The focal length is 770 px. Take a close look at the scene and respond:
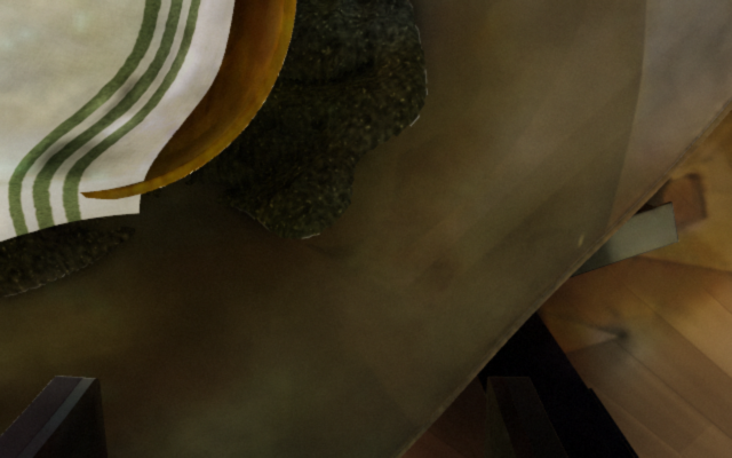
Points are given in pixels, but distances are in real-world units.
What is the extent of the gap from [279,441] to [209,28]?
0.44 metres

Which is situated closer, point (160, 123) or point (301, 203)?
point (160, 123)

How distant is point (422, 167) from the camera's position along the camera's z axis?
0.71m

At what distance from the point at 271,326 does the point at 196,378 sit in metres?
0.09

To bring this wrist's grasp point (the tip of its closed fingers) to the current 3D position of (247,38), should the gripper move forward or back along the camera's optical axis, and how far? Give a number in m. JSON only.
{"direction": "forward", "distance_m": 0.412}

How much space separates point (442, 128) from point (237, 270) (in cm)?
23.1

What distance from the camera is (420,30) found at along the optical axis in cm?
66.7

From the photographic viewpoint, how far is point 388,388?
0.78 m

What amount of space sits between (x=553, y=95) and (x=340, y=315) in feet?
0.93

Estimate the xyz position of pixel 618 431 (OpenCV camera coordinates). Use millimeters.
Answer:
(240, 192, 737)

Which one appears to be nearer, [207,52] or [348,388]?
[207,52]

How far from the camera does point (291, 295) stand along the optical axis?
73.8 cm

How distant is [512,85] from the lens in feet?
2.26

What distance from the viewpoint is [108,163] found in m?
0.50

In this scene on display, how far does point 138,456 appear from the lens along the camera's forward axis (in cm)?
78.4

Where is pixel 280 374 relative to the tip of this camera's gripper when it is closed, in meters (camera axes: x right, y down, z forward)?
(-0.072, 0.110, 0.620)

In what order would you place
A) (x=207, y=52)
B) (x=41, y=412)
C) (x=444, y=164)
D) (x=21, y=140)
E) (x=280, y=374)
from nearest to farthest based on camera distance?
(x=41, y=412) → (x=21, y=140) → (x=207, y=52) → (x=444, y=164) → (x=280, y=374)

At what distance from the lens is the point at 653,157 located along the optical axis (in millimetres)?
733

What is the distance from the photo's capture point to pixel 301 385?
76.9 centimetres

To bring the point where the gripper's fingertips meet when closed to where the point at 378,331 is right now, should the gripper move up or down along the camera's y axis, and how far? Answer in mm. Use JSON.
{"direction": "down", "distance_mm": 66}

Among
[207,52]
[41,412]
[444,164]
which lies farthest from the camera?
[444,164]

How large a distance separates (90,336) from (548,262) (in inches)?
17.54

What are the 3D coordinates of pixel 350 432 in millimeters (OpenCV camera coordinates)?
(-16, 208, 795)

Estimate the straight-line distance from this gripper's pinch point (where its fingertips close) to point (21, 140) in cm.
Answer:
40.8

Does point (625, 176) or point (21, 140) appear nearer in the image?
point (21, 140)

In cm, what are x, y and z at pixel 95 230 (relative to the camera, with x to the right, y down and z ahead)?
(-24.4, 0.2, 70.0)

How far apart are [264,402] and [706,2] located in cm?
55.7
